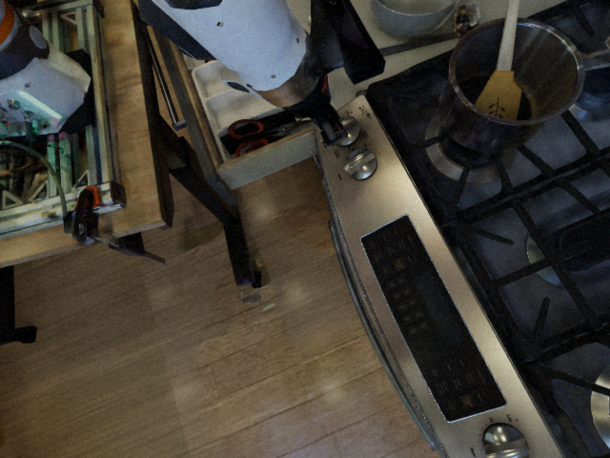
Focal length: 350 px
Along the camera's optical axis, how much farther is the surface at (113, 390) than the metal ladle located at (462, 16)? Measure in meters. 0.77 m, approximately.
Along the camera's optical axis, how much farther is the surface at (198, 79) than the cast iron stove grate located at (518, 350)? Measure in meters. 0.37 m, approximately.
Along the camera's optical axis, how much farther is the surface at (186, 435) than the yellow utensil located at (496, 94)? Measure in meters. 0.84 m, approximately.
